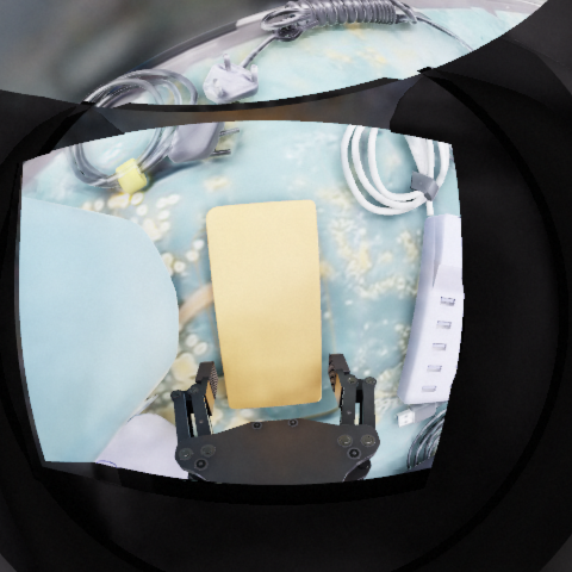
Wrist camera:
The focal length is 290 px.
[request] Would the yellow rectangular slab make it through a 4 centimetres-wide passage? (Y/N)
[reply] N
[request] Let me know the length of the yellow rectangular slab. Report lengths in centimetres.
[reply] 13.5 centimetres
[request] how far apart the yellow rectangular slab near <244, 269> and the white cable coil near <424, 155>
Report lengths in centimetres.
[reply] 14.5 centimetres
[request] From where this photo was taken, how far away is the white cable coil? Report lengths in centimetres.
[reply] 16.4 centimetres
